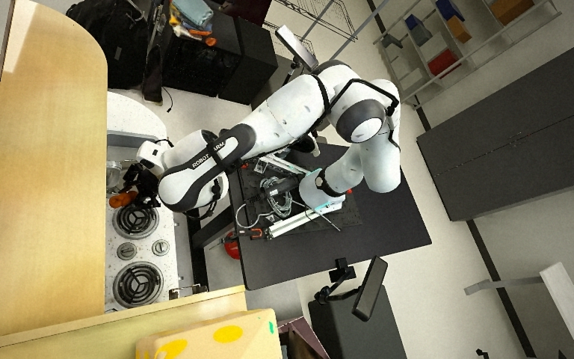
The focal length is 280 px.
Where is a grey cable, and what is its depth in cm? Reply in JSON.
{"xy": [288, 200], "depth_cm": 106.7}
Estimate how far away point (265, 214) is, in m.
0.993
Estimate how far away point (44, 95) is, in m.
0.500
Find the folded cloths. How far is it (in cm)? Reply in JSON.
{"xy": [184, 23], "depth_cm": 148.4}
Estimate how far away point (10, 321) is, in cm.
36.5
